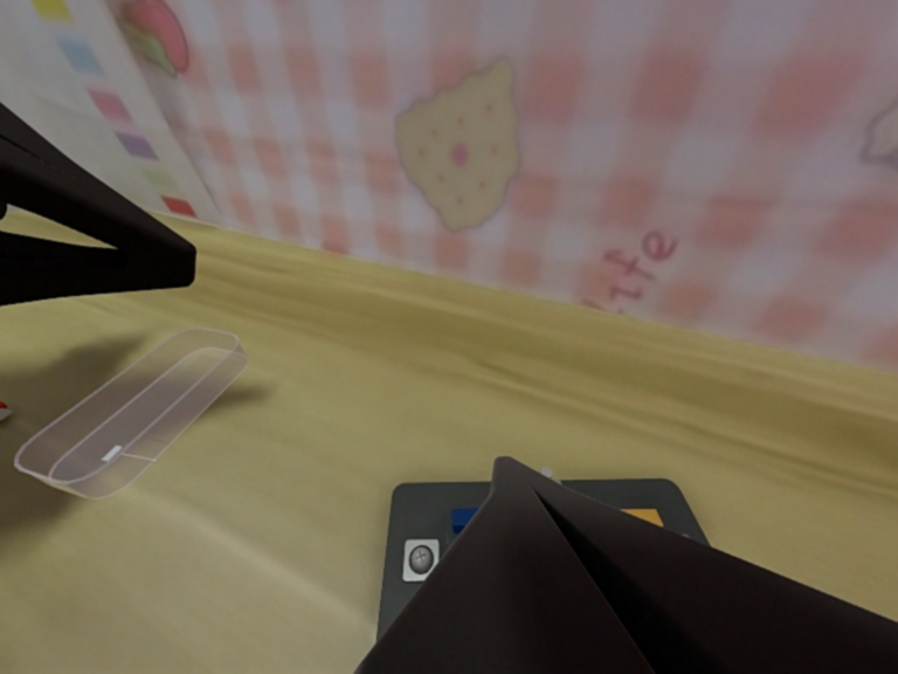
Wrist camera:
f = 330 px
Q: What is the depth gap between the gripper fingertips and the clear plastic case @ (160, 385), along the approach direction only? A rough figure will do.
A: 6cm
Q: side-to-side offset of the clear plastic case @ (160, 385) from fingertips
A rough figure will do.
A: left by 15cm
